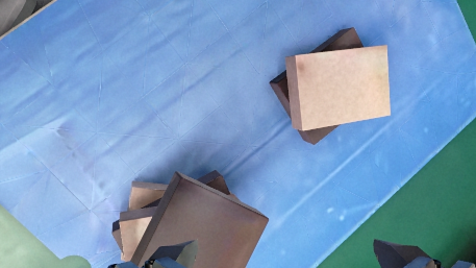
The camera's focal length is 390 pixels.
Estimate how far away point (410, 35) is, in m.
0.433
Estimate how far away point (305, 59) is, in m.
0.343
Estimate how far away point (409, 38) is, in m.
0.433
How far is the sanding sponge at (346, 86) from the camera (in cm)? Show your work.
Real span ≈ 9.8 cm
Opposite edges: (288, 94), (388, 82)
Span in pixels = √((388 - 288)² + (94 - 82)²) = 101 px
Depth = focal length · real span / span in pixels = 390 · 9.8 / 101 = 37.8 cm
